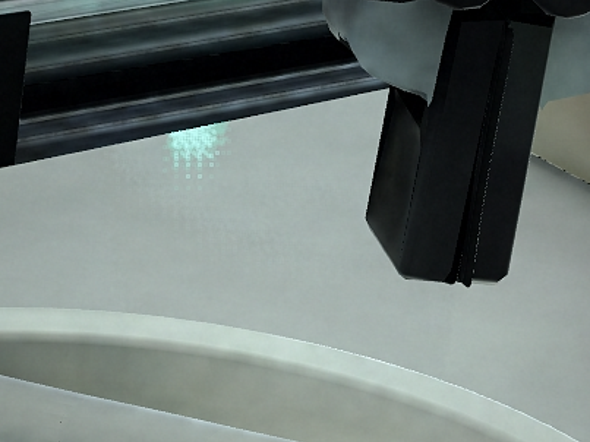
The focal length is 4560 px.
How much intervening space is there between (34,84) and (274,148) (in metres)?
0.09

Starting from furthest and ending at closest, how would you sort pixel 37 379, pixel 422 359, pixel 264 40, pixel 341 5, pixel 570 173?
pixel 264 40 → pixel 570 173 → pixel 422 359 → pixel 37 379 → pixel 341 5

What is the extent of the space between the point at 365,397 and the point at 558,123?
0.888 ft

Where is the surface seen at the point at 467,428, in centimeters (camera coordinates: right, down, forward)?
(2.4, 2.9, 64.6)

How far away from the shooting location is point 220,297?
82.7cm

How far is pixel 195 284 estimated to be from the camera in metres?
0.83

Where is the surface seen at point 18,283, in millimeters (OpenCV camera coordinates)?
(-50, 11, 820)

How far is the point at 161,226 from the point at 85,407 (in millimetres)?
360

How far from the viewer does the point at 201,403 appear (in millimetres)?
659

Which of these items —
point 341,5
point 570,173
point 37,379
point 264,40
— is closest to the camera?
point 341,5

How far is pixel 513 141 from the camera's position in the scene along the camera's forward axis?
0.58 meters

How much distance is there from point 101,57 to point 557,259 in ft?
0.50

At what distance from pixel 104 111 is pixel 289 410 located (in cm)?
34.1

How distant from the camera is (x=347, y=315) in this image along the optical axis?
828 millimetres

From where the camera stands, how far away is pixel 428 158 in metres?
0.58

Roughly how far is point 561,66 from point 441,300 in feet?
0.86

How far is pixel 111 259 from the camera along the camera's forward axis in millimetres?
837

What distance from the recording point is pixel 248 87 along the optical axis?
1022 millimetres

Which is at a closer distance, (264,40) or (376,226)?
(376,226)

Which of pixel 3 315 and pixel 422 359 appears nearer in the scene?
pixel 3 315

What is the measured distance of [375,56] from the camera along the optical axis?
0.58m

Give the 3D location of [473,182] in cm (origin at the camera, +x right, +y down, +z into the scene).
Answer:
(2.3, -0.5, 58.5)

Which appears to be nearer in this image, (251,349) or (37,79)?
(251,349)
